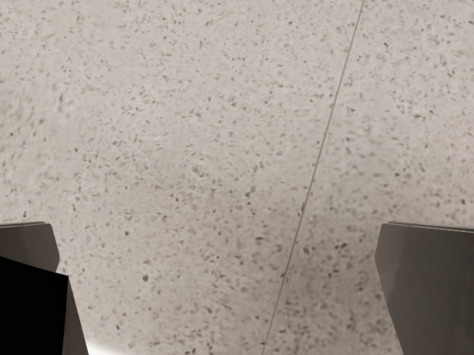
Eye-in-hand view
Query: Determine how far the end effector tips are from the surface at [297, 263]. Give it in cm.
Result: 12.8 cm
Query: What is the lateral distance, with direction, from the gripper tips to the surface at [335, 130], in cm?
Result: Right by 5.2 cm
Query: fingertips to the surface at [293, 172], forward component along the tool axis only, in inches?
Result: 4.4 in
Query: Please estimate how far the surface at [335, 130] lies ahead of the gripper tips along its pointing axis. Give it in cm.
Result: 12.8 cm
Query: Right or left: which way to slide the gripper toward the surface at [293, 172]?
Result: Right
